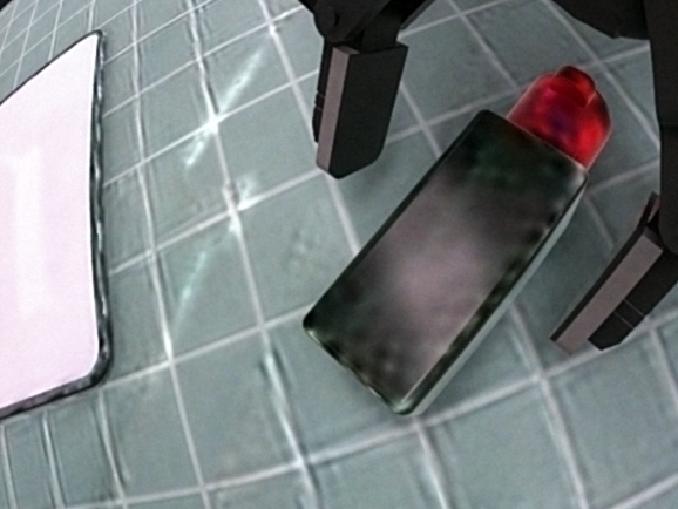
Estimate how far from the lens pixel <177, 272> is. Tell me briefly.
Looks like 0.168 m.
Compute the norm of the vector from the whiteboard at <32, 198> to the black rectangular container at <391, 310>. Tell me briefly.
Approximately 0.207 m.
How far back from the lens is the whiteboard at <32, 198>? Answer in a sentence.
I'd estimate 0.207 m.
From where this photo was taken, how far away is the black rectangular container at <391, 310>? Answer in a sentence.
I'd estimate 0.105 m.
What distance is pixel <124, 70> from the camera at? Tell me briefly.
Roughly 0.224 m from the viewpoint.
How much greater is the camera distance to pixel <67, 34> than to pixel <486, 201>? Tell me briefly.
Looks like 0.161 m.
